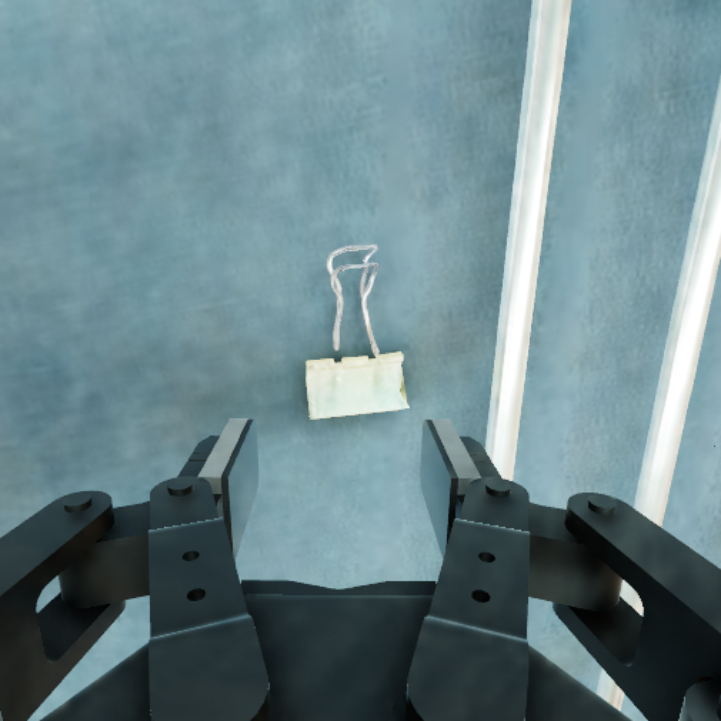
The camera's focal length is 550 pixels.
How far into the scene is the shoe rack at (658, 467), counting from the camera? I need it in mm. ~187 mm
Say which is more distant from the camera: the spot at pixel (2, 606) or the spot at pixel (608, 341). The spot at pixel (608, 341)
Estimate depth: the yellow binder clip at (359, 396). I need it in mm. ~184 mm
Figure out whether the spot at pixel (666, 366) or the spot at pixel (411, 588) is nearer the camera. The spot at pixel (411, 588)
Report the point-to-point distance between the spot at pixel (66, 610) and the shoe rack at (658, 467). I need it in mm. ~179 mm
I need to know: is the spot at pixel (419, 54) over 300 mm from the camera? No
